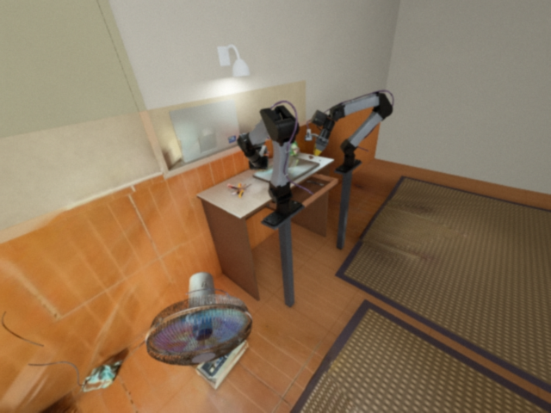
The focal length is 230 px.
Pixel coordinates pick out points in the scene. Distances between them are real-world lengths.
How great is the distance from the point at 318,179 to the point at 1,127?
4.282 feet

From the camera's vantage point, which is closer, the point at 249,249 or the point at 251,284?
the point at 249,249

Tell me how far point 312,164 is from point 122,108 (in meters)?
0.99

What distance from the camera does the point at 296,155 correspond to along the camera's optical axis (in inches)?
63.67

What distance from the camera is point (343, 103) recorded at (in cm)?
121.9

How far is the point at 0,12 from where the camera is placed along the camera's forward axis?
0.62 metres

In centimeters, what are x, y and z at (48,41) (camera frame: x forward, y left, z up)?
(69.5, 69.2, 50.3)

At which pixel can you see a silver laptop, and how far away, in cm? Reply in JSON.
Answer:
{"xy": [302, 167], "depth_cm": 139.2}

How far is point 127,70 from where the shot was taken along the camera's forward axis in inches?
33.64

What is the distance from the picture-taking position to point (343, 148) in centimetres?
129.6

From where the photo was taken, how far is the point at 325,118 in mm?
1225

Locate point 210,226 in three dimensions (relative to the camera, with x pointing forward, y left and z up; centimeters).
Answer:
(136.5, 38.9, -12.1)

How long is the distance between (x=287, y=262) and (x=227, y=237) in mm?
367

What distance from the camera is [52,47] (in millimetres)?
703

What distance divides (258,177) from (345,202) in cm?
60.5

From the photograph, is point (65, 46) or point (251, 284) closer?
point (65, 46)

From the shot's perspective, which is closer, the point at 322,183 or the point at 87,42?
the point at 87,42

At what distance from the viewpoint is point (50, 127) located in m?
0.75

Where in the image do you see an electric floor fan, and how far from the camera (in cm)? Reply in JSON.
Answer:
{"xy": [207, 322], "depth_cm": 81.7}
